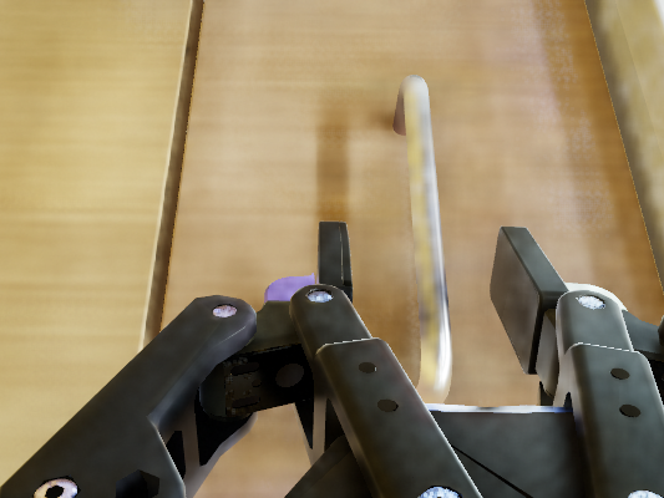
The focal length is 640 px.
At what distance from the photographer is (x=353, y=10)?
0.26 metres

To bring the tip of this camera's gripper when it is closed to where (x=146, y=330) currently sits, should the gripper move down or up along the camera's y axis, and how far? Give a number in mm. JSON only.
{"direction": "down", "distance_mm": 23}

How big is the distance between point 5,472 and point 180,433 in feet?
0.32

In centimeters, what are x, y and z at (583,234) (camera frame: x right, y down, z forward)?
(8.3, -0.5, 21.2)

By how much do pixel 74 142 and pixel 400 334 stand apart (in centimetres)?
13.2

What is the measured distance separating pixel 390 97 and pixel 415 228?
7.8 cm

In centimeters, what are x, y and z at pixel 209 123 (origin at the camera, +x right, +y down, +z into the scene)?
(-4.4, -4.5, 23.0)

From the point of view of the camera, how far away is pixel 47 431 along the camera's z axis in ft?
0.58

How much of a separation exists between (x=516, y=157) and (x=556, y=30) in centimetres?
6.7

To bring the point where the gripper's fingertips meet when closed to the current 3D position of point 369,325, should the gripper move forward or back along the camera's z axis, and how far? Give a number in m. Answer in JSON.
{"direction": "forward", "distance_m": 0.019}

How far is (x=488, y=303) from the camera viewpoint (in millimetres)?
199

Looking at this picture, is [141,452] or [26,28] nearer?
[141,452]

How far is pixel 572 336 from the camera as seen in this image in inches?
4.63

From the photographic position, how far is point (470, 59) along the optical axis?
24.8 cm

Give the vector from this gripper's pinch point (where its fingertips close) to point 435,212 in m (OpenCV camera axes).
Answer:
(0.005, -0.012, 0.003)

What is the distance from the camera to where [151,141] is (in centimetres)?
22.5

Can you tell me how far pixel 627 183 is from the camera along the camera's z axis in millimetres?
222

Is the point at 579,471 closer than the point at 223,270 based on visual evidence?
Yes

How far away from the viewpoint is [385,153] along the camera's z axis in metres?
0.23

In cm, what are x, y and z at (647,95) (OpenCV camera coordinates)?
(10.9, -5.3, 22.4)

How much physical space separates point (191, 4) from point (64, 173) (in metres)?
0.09

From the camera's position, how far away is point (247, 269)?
0.20 meters

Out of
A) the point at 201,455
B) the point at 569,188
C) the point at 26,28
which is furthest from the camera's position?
the point at 26,28

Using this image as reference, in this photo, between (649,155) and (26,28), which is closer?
(649,155)

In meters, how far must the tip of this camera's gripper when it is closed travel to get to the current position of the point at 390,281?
0.03

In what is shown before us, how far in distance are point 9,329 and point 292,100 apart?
0.403 ft

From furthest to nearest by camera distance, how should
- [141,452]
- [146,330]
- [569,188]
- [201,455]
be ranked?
[569,188] → [146,330] → [201,455] → [141,452]
